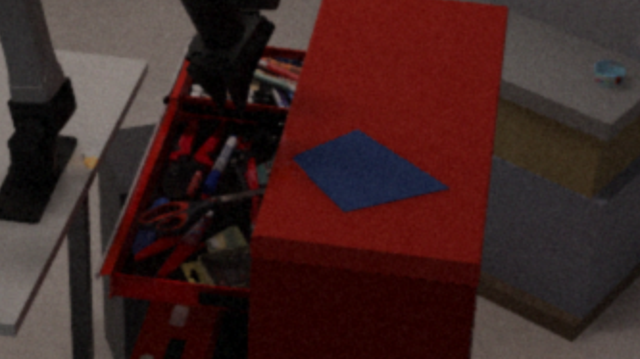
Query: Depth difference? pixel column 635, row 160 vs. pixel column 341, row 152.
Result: About 1.33 m.
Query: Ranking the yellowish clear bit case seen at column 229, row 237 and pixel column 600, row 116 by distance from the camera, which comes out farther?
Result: My answer is pixel column 600, row 116.
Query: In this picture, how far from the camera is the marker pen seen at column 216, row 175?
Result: 2.24 m or so.
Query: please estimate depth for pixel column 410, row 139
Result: I'd estimate 2.10 m.
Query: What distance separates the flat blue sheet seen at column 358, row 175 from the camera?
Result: Depth: 2.03 m.
